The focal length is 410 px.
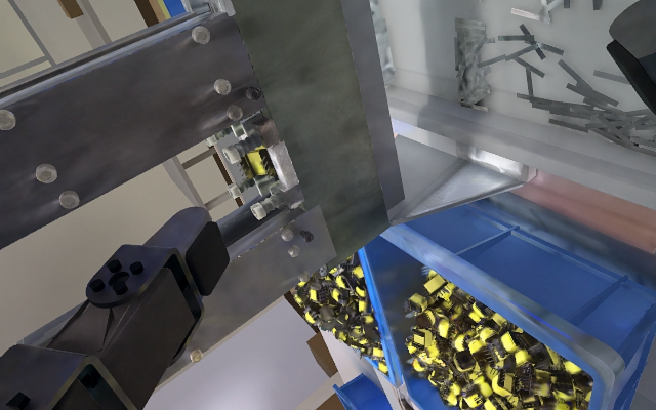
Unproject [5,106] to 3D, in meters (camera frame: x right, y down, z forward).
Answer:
(-0.117, -0.036, 0.149)

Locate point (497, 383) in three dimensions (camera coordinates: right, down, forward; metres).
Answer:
(0.158, 0.167, 0.384)

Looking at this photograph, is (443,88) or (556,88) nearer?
(556,88)

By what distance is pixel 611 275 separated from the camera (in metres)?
0.29

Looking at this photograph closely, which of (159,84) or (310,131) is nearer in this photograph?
(159,84)

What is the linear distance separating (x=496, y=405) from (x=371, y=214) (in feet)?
0.81

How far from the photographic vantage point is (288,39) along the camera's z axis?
0.660 feet

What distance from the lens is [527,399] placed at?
14.79 inches

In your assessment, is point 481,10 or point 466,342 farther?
point 466,342

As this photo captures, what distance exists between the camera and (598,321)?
257 millimetres

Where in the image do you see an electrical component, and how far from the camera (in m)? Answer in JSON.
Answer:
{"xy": [537, 384], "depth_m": 0.350}

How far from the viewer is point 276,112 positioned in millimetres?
213

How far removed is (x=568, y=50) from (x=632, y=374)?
0.798 feet

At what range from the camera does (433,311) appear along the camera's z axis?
47.1 centimetres

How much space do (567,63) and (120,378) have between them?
10.19 inches

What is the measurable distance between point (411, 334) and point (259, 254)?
13.14 inches

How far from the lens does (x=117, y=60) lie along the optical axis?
0.16 meters

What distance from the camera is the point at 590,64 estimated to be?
0.22 meters
